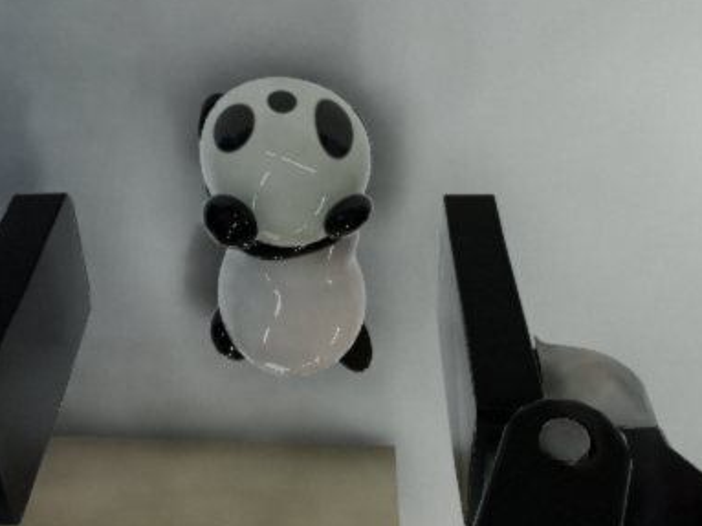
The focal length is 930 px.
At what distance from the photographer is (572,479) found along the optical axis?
0.280 ft

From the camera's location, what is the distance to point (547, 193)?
144mm

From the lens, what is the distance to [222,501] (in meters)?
0.169

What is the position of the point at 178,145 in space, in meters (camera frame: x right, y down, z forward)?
(-0.026, -0.018, 0.138)

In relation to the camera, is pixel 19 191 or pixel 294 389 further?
pixel 294 389

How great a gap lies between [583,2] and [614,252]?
0.147 ft

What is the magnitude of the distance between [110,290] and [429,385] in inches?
2.31

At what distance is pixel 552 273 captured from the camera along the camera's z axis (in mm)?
155

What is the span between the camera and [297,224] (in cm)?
11.9

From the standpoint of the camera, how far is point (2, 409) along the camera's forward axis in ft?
0.337

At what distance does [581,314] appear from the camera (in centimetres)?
16.1

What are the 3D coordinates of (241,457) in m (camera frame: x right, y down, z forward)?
(-0.020, 0.035, 0.177)

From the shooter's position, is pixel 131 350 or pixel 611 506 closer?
pixel 611 506

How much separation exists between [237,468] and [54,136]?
2.81 inches

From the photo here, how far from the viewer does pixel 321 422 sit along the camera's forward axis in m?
0.178

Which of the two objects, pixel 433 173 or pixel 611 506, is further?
pixel 433 173

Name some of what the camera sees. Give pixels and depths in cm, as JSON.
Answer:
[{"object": "toy panda", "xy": [257, 145], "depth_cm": 11.7}]

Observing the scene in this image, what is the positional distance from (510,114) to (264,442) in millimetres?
81
